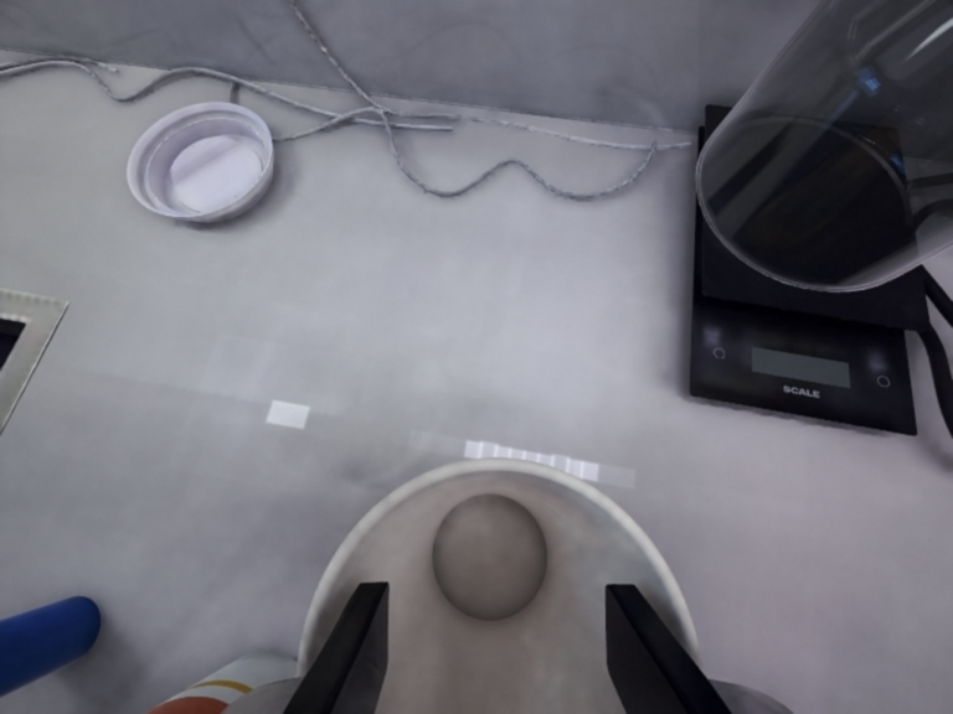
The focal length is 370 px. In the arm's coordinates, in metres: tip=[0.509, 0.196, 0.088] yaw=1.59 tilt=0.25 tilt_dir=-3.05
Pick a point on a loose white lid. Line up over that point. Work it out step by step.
Loose white lid: at (181, 156)
Where the gripper would land: (490, 538)
Error right in the image ~ -0.211 m
Error up in the image ~ 0.240 m
Image right, in the arm's axes = (cos(yaw), sin(yaw)) = (cos(1.59), sin(1.59)) = (-0.019, 1.000)
Image up, in the arm's axes = (-sin(yaw), cos(yaw)) = (-1.000, -0.019)
Move = error right * image right + error up * image up = -0.211 * (-0.019, 1.000) + 0.240 * (-1.000, -0.019) = (-0.236, -0.216) m
New position = tip + move = (0.509, 0.196) + (-0.236, -0.216) = (0.273, -0.020) m
Length of the move = sqrt((-0.236)**2 + (-0.216)**2) = 0.320 m
Lined up before moving (within 0.02 m)? 0.320 >= 0.02, so no
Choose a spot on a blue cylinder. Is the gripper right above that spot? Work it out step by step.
Blue cylinder: at (25, 635)
Where the gripper would land: (490, 538)
Error right in the image ~ -0.198 m
Error up in the image ~ -0.034 m
Image right, in the arm's axes = (cos(yaw), sin(yaw)) = (cos(1.59), sin(1.59)) = (-0.019, 1.000)
Image up, in the arm's axes = (-sin(yaw), cos(yaw)) = (-1.000, -0.019)
Move = error right * image right + error up * image up = -0.198 * (-0.019, 1.000) + (-0.034) * (-1.000, -0.019) = (0.038, -0.197) m
New position = tip + move = (0.509, 0.196) + (0.038, -0.197) = (0.547, -0.001) m
Length of the move = sqrt(0.038**2 + (-0.197)**2) = 0.201 m
Lined up (within 0.02 m)? 0.201 >= 0.02, so no
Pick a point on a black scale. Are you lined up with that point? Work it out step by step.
Black scale: at (849, 372)
Where the gripper would land: (490, 538)
Error right in the image ~ 0.194 m
Error up in the image ~ 0.085 m
Image right, in the arm's axes = (cos(yaw), sin(yaw)) = (cos(1.59), sin(1.59)) = (-0.019, 1.000)
Image up, in the arm's axes = (-sin(yaw), cos(yaw)) = (-1.000, -0.019)
Move = error right * image right + error up * image up = 0.194 * (-0.019, 1.000) + 0.085 * (-1.000, -0.019) = (-0.089, 0.192) m
New position = tip + move = (0.509, 0.196) + (-0.089, 0.192) = (0.420, 0.388) m
Length of the move = sqrt((-0.089)**2 + 0.192**2) = 0.212 m
Lined up (within 0.02 m)? 0.212 >= 0.02, so no
